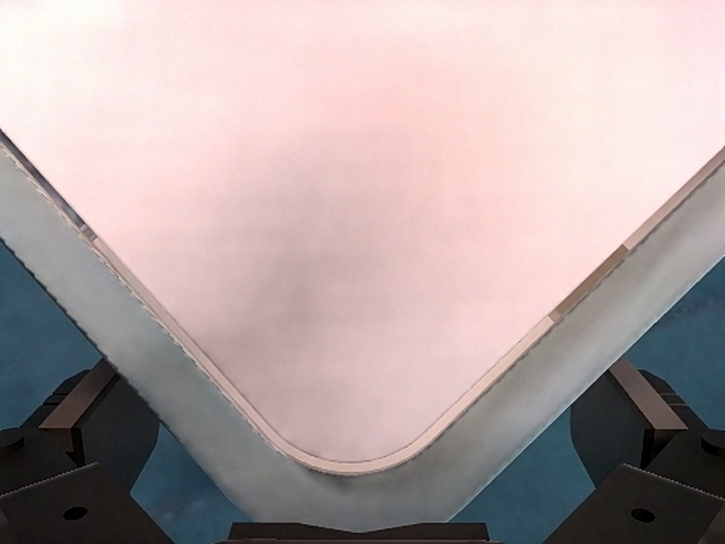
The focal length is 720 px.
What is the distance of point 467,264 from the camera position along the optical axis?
115mm

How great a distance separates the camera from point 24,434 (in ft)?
0.348

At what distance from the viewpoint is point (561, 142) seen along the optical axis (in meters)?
0.116

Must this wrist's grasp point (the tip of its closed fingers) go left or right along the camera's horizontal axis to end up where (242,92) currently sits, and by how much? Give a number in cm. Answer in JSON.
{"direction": "left", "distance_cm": 2.0}

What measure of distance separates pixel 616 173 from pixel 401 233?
3.6 cm

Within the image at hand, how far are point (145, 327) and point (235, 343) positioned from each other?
15 millimetres

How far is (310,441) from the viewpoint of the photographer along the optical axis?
4.44 inches

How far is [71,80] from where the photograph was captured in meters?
0.120

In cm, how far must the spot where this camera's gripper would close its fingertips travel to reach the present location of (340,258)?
4.6

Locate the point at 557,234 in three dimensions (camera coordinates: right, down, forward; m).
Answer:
(0.031, -0.006, 0.115)

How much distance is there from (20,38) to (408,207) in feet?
0.232

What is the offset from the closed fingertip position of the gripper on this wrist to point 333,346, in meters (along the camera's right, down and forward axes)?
(-0.005, -0.011, -0.040)

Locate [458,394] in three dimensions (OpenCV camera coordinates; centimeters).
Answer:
(1.5, 1.9, 11.3)

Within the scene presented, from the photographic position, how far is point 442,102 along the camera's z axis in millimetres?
118

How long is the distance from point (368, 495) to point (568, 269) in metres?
0.047

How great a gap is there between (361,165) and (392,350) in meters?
0.030

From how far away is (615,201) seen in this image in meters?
0.115

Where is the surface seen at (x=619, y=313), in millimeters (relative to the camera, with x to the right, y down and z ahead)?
(40, 7, 113)

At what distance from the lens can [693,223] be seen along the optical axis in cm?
11.4

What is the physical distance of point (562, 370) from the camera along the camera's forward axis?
0.370ft

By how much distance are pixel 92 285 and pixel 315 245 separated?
36 mm
